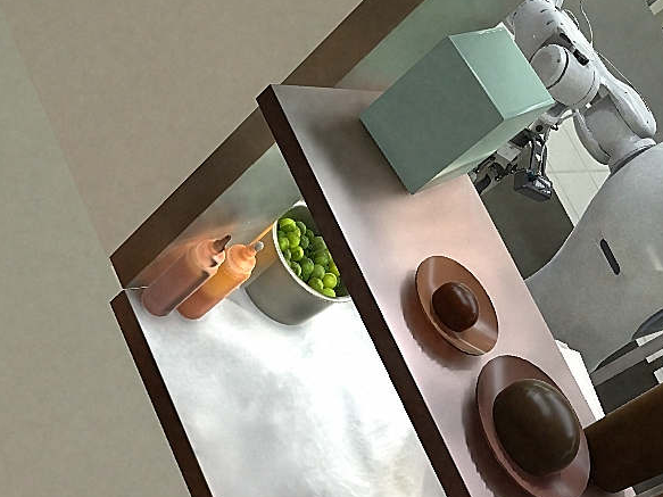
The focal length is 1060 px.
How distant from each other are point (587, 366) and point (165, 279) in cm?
94.8

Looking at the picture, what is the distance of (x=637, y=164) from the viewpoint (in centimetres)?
185.0

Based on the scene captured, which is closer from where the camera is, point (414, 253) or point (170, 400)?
point (414, 253)

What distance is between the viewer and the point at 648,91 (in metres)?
3.25

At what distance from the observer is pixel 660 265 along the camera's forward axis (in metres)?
1.77

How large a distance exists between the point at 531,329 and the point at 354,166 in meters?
0.28

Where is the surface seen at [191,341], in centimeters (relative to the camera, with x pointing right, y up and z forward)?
(-20.2, -13.5, 154.3)

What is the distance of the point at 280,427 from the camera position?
156.4 centimetres

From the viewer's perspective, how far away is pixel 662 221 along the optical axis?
177.9cm

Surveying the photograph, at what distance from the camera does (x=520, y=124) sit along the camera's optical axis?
1210mm

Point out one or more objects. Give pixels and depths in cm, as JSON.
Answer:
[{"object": "reddish-brown squeeze bottle", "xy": [205, 257], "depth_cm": 143.7}, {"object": "pale green box", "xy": [486, 75], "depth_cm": 114.2}, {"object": "tall brown container", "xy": [630, 445], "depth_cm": 110.2}]

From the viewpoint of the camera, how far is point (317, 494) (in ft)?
5.06

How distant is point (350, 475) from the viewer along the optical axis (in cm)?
160.3

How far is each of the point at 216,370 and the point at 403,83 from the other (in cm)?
56.7

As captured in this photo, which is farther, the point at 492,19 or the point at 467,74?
the point at 492,19

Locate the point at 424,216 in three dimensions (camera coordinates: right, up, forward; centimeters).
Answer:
(10.6, 3.6, 120.6)

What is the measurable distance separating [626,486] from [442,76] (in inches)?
19.26

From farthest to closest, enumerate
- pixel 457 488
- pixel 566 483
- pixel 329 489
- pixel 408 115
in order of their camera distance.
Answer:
1. pixel 329 489
2. pixel 408 115
3. pixel 566 483
4. pixel 457 488
